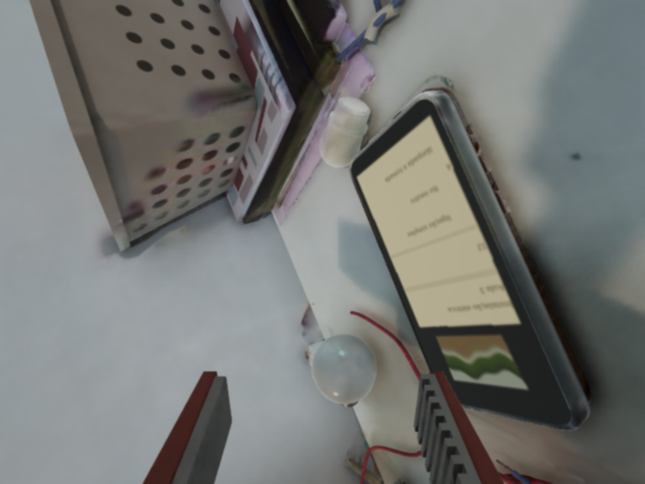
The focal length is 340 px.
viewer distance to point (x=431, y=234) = 0.18 meters
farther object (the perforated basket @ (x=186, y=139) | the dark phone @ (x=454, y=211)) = the perforated basket
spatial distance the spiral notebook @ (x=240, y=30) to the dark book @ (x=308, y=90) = 0.08 meters
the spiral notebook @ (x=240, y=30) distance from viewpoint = 0.24 meters
